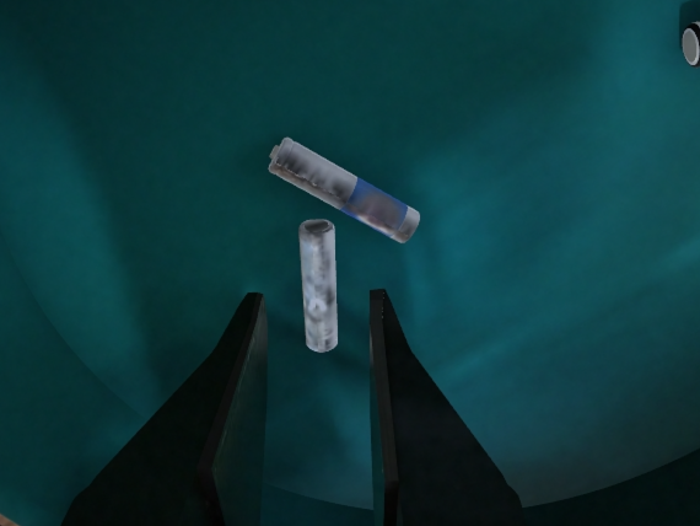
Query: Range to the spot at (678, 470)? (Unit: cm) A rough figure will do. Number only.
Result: 23
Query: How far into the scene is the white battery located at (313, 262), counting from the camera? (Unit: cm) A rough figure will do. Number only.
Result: 17
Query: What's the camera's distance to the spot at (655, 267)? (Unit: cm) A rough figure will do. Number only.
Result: 19
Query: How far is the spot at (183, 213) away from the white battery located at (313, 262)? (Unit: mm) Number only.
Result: 40
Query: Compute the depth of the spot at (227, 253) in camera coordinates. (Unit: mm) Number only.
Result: 179
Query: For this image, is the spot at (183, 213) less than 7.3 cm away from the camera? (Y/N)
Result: N
